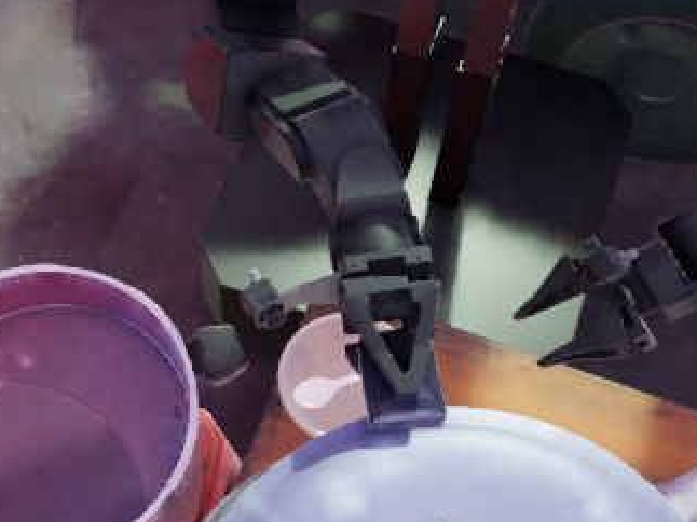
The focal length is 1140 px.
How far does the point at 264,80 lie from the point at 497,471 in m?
0.424

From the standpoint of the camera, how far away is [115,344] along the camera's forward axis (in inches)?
50.92

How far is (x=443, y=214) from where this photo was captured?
6.164ft

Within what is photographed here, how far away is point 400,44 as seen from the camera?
5.168ft

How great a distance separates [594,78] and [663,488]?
1033 millimetres

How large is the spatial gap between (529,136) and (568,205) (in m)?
0.144

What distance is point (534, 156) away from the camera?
1.942m

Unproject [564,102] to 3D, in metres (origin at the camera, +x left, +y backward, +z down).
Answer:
(-0.367, -1.998, -0.272)

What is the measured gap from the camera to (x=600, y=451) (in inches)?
31.06

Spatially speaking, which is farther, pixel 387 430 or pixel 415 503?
pixel 387 430

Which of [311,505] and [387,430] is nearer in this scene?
[311,505]

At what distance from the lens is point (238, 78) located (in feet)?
3.302

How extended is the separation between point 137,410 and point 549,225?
86.7cm

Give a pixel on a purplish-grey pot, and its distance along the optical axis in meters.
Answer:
(14,464), 1.219 meters

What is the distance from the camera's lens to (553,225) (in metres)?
1.881

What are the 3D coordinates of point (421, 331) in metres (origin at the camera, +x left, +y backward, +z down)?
(-0.049, -0.786, 0.048)

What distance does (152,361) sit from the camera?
1286 mm
